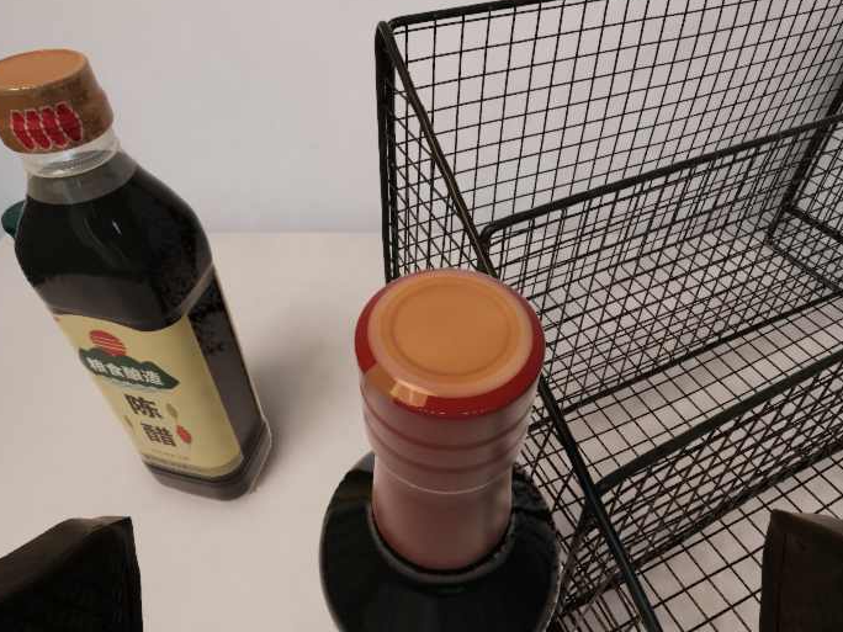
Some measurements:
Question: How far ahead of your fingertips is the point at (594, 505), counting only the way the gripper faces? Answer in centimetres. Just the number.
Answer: 9.3

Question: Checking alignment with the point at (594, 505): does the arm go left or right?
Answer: right

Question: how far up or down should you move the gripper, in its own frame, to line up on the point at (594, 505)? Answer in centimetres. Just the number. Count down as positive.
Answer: 3.7

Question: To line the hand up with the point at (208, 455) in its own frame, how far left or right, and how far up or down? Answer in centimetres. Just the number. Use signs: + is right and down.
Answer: -10.9, 7.1

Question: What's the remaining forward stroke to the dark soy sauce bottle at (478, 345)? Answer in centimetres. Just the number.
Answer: 2.2

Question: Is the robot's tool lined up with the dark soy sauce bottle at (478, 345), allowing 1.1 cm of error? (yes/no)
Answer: No

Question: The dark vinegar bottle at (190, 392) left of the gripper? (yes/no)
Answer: Yes

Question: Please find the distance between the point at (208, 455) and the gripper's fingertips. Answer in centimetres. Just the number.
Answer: 24.7

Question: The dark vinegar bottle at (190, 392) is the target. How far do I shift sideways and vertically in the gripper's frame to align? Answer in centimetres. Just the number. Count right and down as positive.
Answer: -10.5, 3.0

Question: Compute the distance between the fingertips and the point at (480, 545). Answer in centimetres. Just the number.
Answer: 5.2

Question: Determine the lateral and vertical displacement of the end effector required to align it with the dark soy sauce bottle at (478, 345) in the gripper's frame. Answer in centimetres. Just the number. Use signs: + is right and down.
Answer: 0.6, -2.5

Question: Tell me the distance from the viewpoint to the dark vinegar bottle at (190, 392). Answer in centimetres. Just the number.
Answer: 24.6

